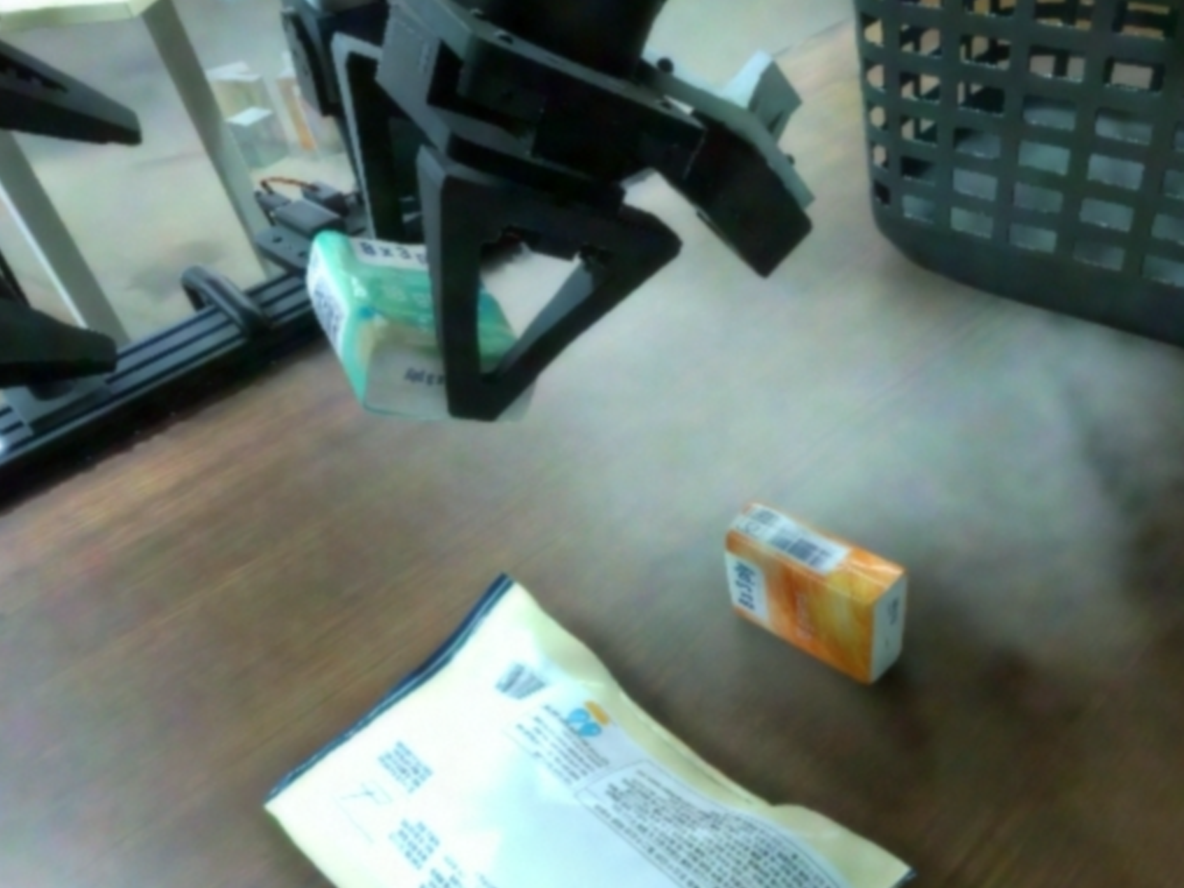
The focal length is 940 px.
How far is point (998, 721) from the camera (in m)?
0.363
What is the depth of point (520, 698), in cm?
35.9
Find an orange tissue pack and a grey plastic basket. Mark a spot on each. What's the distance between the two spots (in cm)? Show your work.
Orange tissue pack: at (770, 569), depth ~ 36.8 cm
Grey plastic basket: at (1098, 189), depth ~ 46.4 cm
Offset in the image plane ~ 25.2 cm
Depth offset = 46.4 - 36.8 = 9.6 cm
Distance = sqrt(offset in the image plane**2 + depth offset**2) = sqrt(25.2**2 + 9.6**2) = 27.0 cm
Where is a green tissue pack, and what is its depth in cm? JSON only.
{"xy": [383, 292], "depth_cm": 27.9}
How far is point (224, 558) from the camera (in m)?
0.461
